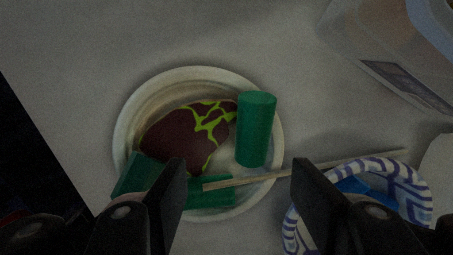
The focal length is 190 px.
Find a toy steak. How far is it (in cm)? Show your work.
Pixel: (185, 127)
Edge pixels: (167, 112), (217, 147)
Apparent size = sqrt((217 - 167)^2 + (147 - 112)^2) = 61 px
True size ≈ 5.3 cm
Distance from the camera = focal length * true size / apparent size = 190 * 5.3 / 61 = 16.5 cm
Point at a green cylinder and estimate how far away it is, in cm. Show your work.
Pixel: (251, 154)
Edge pixels: (245, 167), (259, 90)
Apparent size = sqrt((259 - 245)^2 + (167 - 90)^2) = 78 px
True size ≈ 6.5 cm
Distance from the camera = focal length * true size / apparent size = 190 * 6.5 / 78 = 15.8 cm
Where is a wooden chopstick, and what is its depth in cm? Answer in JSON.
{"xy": [259, 178], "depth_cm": 17.4}
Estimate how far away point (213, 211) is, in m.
0.194
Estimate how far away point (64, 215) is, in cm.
20.2
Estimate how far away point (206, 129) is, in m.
0.169
